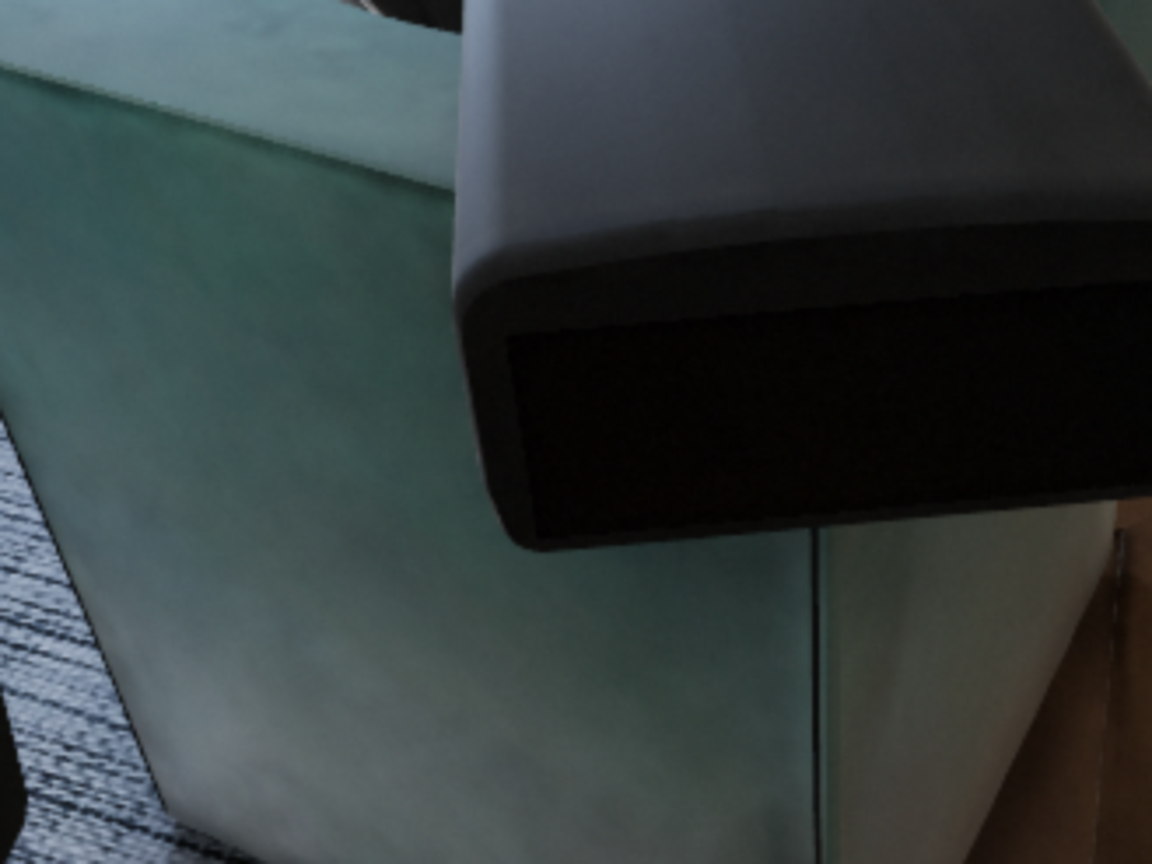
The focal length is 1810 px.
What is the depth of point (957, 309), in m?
0.105
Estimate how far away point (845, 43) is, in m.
0.118
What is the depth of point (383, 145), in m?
0.161
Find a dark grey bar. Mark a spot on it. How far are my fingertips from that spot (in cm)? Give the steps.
Where the fingertips would meet: pixel (758, 708), depth ≈ 8.8 cm
Dark grey bar: pixel (863, 43), depth ≈ 11.8 cm
Ahead = object depth - fingertip depth = 11.8 - 8.8 = 3.0 cm
Right of the fingertips ≈ 0.7 cm
Down from the fingertips ≈ -3.9 cm
Distance = √(ahead² + right² + down²) = √(3.0² + 0.7² + (-3.9)²) = 5.0 cm
